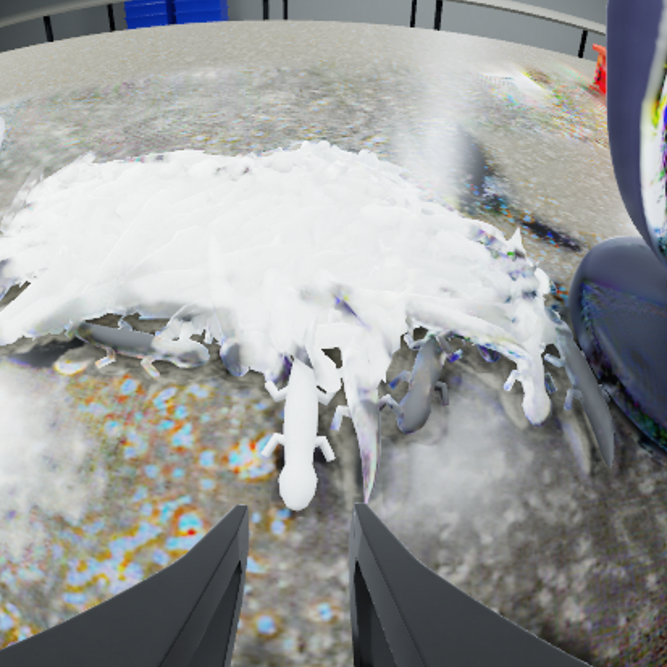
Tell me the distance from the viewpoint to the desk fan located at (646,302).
I'd estimate 19.5 centimetres.
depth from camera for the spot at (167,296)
About 20.5 centimetres from the camera.
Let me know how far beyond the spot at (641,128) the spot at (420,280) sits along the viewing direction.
Looks like 10.7 centimetres.
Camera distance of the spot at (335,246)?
I'd say 22.8 centimetres.
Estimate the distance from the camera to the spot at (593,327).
Looks like 19.9 centimetres.
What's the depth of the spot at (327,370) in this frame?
Maybe 18.2 centimetres.
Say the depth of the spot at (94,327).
19.0 centimetres or so.
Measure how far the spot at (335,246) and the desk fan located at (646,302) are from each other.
17.7 centimetres or so.
